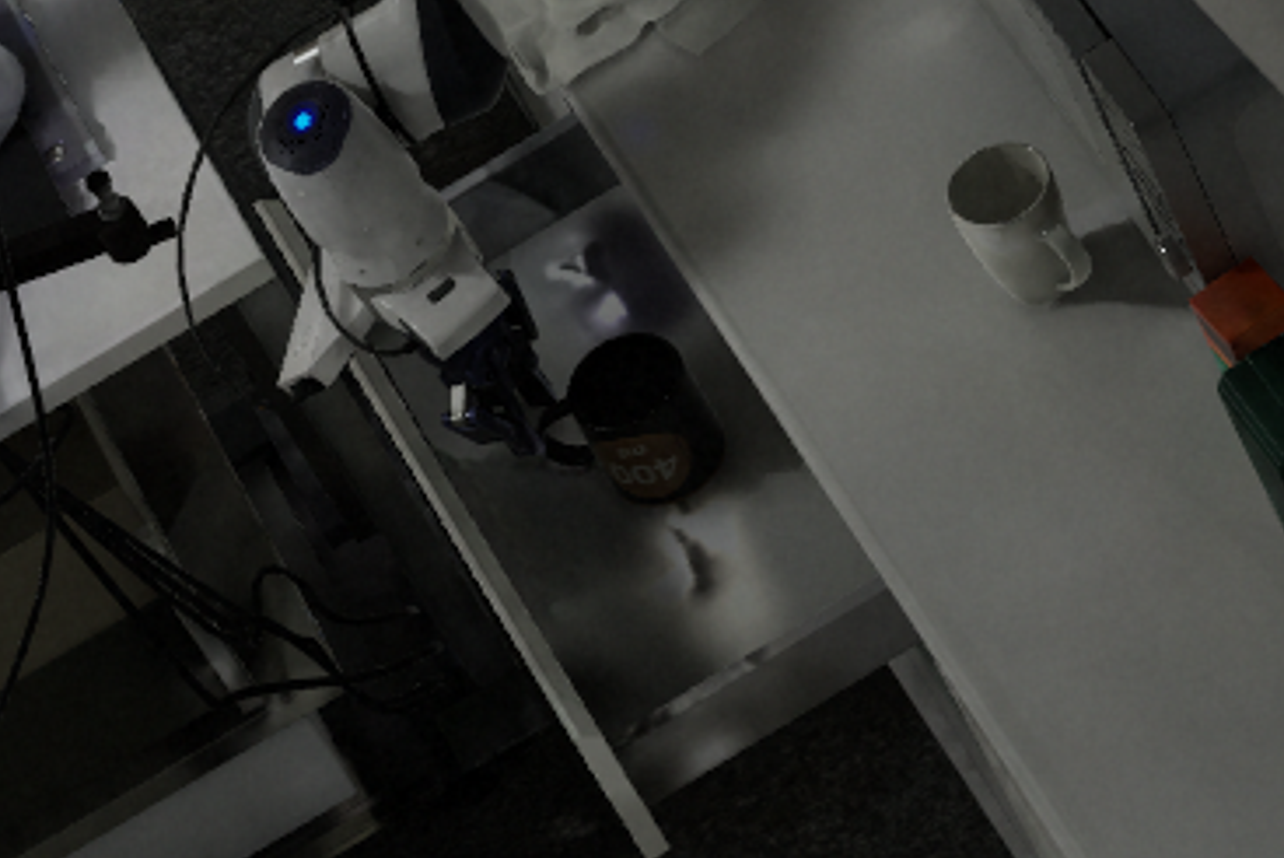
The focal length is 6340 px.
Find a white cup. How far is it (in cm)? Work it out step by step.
Pixel: (1030, 260)
Opposite edges: (979, 149), (1055, 300)
Span in the image = √((1055 - 979)² + (300 - 149)²) = 169 px
Real span ≈ 11.5 cm
Distance = focal length × real span / span in the image = 6340 × 11.5 / 169 = 431.4 cm
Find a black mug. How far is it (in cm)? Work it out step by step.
Pixel: (645, 379)
Opposite edges: (573, 373), (713, 477)
Span in the image = √((713 - 573)² + (477 - 373)²) = 174 px
Real span ≈ 12.3 cm
Distance = focal length × real span / span in the image = 6340 × 12.3 / 174 = 448.2 cm
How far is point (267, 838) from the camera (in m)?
5.216
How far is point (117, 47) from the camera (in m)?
4.910
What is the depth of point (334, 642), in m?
5.342
